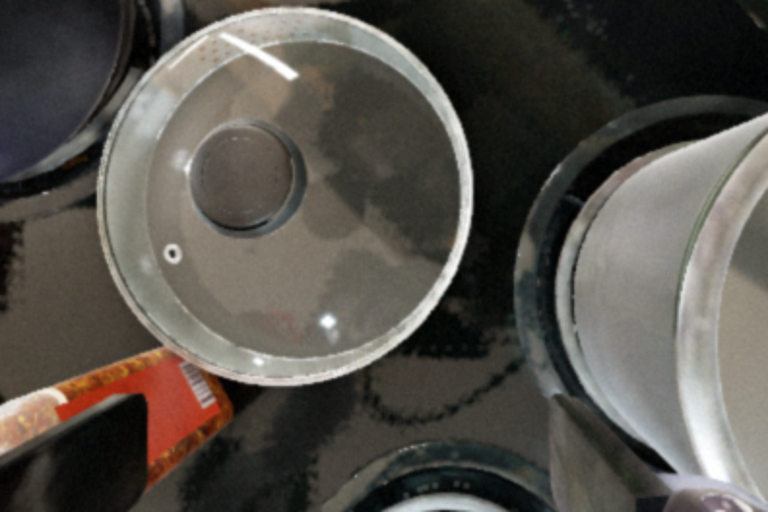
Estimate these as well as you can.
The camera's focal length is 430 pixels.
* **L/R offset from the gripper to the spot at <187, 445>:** 9.7 centimetres to the left
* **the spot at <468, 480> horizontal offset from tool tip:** 4.7 centimetres to the right
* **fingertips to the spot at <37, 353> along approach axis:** 16.0 centimetres
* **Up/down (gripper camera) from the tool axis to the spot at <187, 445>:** down
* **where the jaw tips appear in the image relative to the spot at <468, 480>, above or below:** above
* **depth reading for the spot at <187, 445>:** 20.7 centimetres
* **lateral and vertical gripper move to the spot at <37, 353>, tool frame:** 22.1 centimetres to the left and 2.8 centimetres down
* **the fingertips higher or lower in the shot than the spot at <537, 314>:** lower
